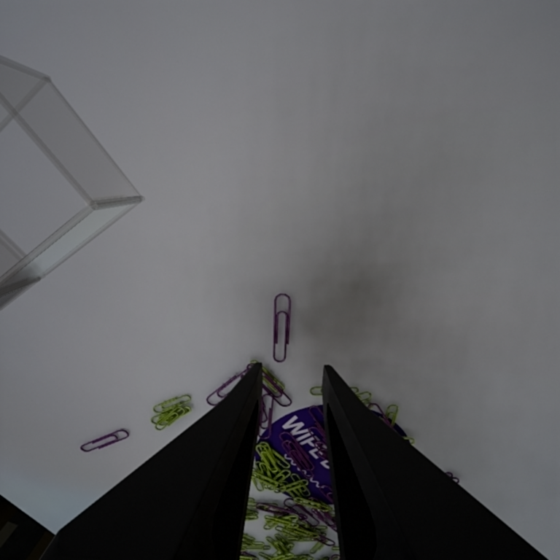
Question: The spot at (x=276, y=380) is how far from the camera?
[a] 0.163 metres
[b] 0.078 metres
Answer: [a] 0.163 metres

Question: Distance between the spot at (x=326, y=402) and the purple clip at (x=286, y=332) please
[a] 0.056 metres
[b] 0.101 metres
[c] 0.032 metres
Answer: [a] 0.056 metres

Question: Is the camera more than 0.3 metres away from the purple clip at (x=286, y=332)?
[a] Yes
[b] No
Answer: [b] No

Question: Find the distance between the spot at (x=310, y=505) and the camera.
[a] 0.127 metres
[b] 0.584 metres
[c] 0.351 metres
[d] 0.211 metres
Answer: [d] 0.211 metres

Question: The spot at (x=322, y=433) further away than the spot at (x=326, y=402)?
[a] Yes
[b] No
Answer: [a] Yes

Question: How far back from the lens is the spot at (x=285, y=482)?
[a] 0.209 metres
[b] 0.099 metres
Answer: [a] 0.209 metres

